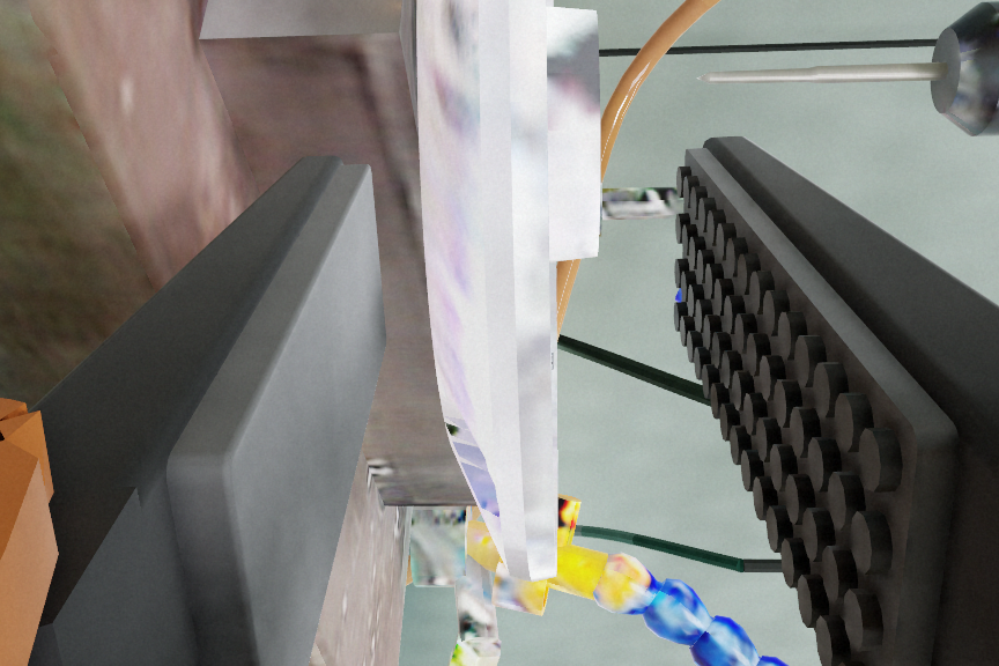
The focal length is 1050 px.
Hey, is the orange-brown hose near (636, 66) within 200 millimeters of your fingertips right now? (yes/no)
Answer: No
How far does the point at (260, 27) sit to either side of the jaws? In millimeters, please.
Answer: 32 millimeters to the left, approximately.
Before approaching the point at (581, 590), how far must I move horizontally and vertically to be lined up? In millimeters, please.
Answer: 21 millimeters to the right and 136 millimeters down should do it.
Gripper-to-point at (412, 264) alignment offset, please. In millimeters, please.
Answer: Shift it 16 millimeters to the left and 19 millimeters down.
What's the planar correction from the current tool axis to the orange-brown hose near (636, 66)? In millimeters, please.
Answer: To center the orange-brown hose near (636, 66) on the tool axis, the gripper moves 66 millimeters to the right and 37 millimeters down.
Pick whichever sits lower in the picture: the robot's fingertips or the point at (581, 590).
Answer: The point at (581, 590) is lower in the picture.
